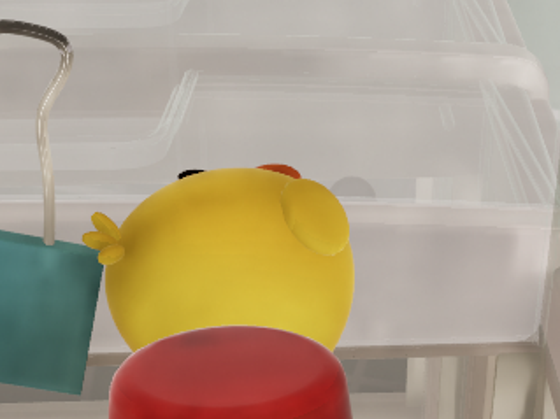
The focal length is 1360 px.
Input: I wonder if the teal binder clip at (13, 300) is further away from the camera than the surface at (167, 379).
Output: yes
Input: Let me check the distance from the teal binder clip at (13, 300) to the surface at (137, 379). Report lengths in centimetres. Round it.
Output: about 10 cm
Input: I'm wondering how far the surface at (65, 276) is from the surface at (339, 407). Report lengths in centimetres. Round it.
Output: about 11 cm
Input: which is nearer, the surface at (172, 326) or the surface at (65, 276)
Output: the surface at (172, 326)
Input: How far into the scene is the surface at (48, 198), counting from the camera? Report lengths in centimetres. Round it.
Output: about 20 cm
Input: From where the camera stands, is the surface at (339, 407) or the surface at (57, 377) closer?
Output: the surface at (339, 407)
